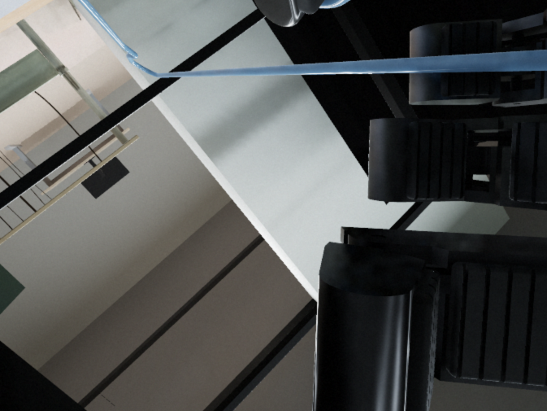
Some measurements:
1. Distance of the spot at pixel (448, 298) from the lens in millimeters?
About 69 mm.
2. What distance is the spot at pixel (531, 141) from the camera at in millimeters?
About 92 mm.
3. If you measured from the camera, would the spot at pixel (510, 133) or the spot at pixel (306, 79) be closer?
The spot at pixel (510, 133).
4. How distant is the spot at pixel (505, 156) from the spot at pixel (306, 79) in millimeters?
About 1644 mm.
